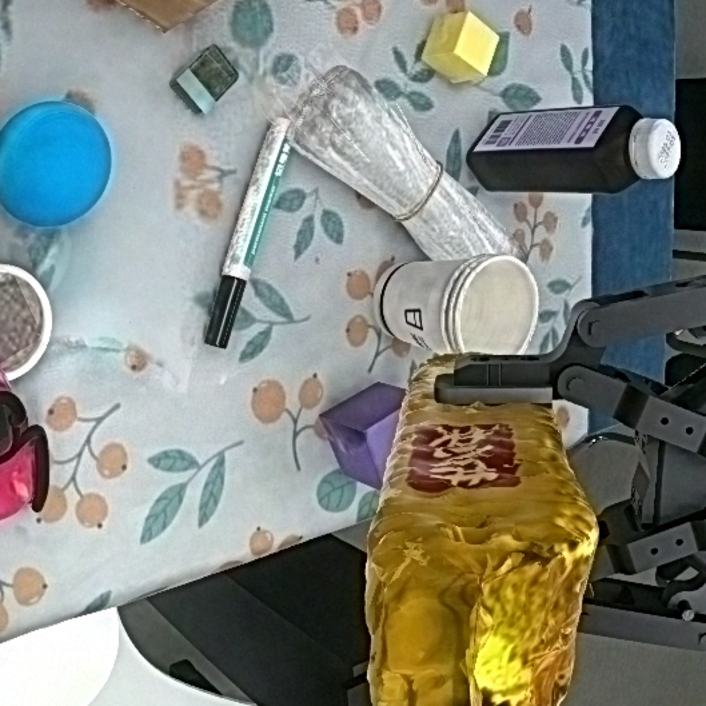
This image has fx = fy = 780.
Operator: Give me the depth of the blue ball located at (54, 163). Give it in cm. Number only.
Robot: 34.2
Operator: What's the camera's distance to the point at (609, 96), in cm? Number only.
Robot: 67.1
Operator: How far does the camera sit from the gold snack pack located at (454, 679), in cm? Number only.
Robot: 14.6
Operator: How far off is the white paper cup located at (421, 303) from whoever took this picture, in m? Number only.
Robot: 0.495
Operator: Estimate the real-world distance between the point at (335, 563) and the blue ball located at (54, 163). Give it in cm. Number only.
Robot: 53.6
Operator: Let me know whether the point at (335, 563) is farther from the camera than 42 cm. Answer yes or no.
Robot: Yes
